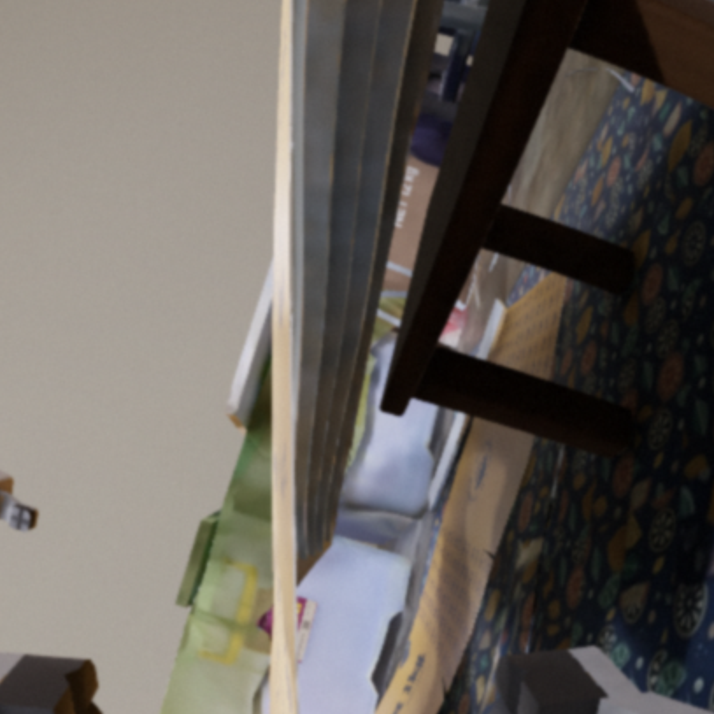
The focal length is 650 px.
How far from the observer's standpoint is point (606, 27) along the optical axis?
0.213 meters

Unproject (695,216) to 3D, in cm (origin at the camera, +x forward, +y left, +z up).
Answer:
(46.0, -26.5, 11.9)

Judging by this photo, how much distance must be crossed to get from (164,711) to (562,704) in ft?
3.934

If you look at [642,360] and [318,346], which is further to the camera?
[642,360]

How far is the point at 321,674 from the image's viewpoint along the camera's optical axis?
1.122 metres

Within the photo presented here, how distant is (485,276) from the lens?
55.08 inches

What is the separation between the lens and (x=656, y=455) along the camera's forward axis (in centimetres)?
43.3

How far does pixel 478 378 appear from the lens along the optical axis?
0.483m

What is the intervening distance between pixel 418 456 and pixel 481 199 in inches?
43.58

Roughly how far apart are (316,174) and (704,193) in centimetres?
40.0

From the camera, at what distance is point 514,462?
81.4cm

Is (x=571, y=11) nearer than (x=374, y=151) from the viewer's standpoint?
No

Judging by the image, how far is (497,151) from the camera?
0.876ft

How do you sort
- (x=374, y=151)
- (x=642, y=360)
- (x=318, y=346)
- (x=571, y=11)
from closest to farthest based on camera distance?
(x=374, y=151)
(x=571, y=11)
(x=318, y=346)
(x=642, y=360)

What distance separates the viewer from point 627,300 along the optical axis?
0.570 metres

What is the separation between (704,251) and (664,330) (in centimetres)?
7.3

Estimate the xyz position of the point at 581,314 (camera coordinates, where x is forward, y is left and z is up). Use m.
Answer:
(0.698, -0.250, 0.053)
